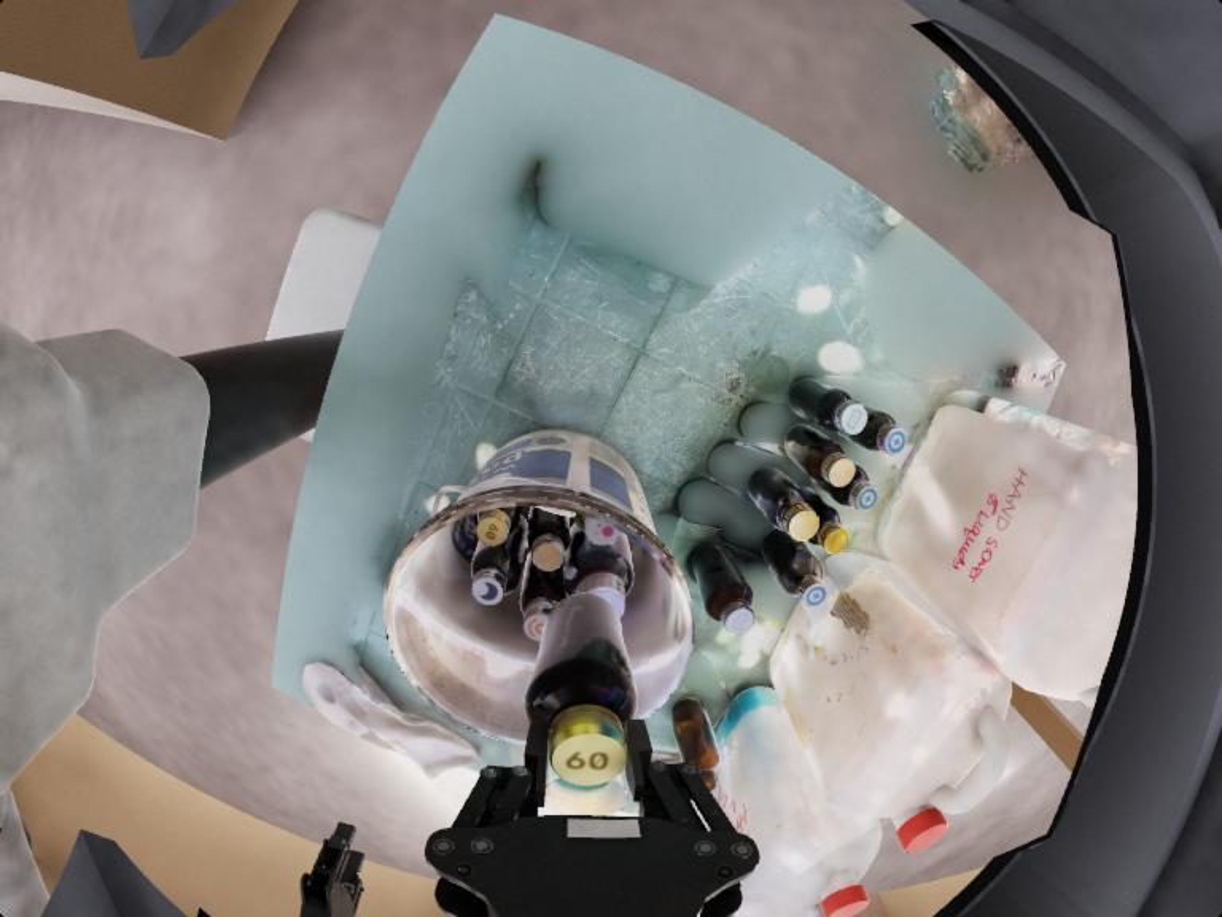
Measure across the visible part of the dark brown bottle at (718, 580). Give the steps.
Physical span ≈ 4.7 cm
Opposite edges: (698, 591), (739, 570)
Apparent span = √((739 - 698)² + (591 - 570)²) = 46 px
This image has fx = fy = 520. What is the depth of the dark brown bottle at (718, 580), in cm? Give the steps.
Depth = focal length × physical span / apparent span = 520 × 4.7 / 46 = 53.1 cm
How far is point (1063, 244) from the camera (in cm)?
117.5
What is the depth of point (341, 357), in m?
0.489
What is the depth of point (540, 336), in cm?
49.7
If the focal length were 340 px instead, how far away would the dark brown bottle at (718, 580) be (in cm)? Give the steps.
Depth = focal length × physical span / apparent span = 340 × 4.7 / 46 = 34.7 cm
